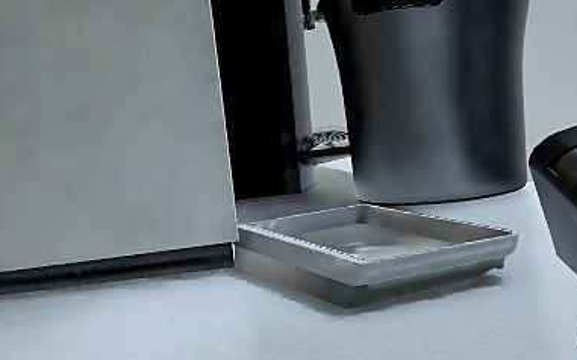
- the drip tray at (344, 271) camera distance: 49.9cm.
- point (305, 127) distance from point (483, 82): 21.5cm.
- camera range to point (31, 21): 59.6cm.
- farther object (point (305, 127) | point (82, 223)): Point (305, 127).
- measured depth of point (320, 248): 53.4cm.
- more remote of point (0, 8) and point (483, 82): Point (483, 82).
